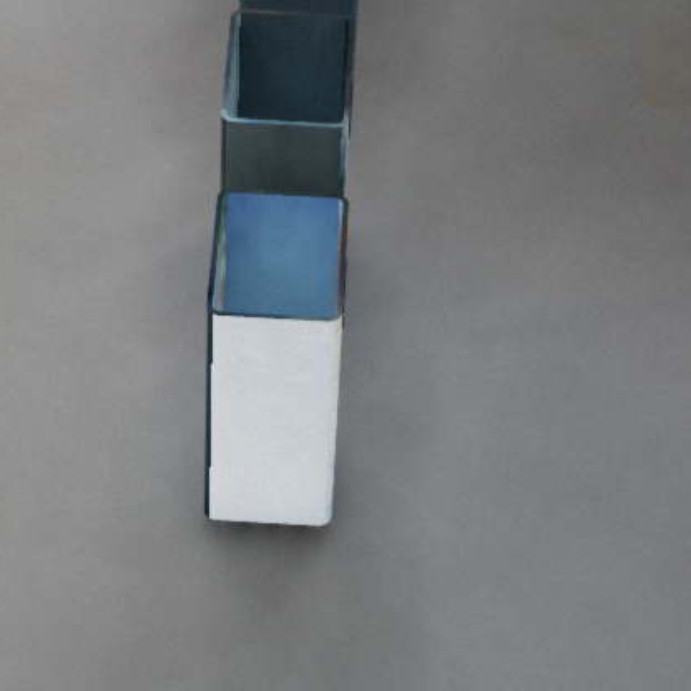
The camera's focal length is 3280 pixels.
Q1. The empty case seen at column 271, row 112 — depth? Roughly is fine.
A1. Roughly 82 cm

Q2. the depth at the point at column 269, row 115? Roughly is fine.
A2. Roughly 82 cm

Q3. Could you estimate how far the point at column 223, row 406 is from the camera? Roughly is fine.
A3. Roughly 74 cm

